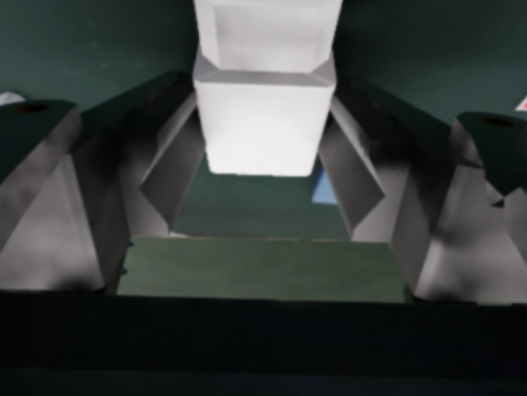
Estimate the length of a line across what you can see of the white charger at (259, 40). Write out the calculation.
Real size ≈ 3.3 cm
Edge pixels: (200, 40), (333, 40)
Size in pixels = 333 - 200 = 133 px
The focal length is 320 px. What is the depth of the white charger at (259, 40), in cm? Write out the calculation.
Depth = focal length · real size / size in pixels = 320 · 3.3 / 133 = 7.9 cm
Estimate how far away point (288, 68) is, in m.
0.08
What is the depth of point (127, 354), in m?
0.02
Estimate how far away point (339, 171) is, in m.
0.08
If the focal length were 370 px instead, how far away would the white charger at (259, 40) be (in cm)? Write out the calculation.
Depth = focal length · real size / size in pixels = 370 · 3.3 / 133 = 9.2 cm
